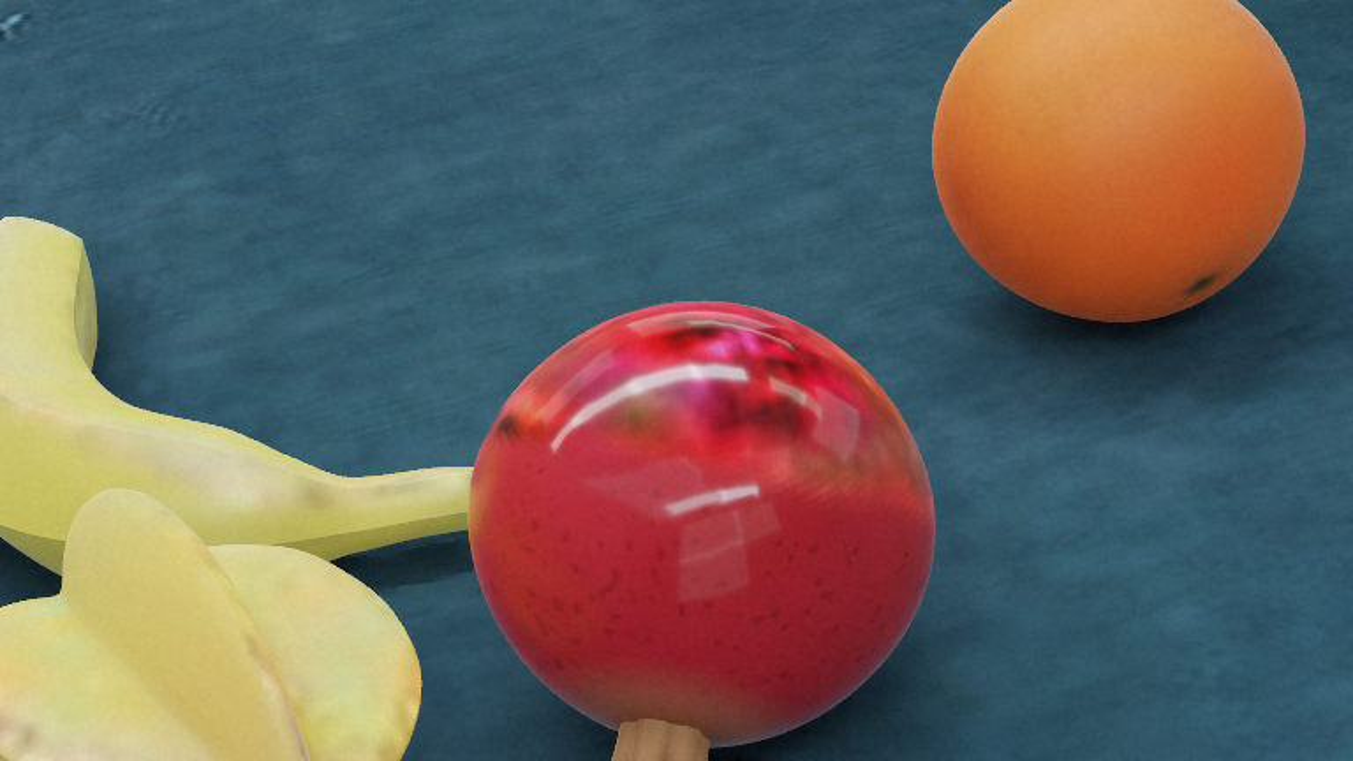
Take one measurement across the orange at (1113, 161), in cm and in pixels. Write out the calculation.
Real span ≈ 7.6 cm
Edge pixels: (932, 161), (1303, 161)
Span in pixels = 1303 − 932 = 371 px
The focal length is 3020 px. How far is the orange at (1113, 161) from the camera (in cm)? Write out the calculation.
Depth = focal length × real span / span in pixels = 3020 × 7.6 / 371 = 61.9 cm
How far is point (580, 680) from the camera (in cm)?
49.3
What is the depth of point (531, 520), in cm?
48.6
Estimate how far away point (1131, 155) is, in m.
0.598
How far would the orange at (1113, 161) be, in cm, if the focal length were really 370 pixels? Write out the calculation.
Depth = focal length × real span / span in pixels = 370 × 7.6 / 371 = 7.6 cm
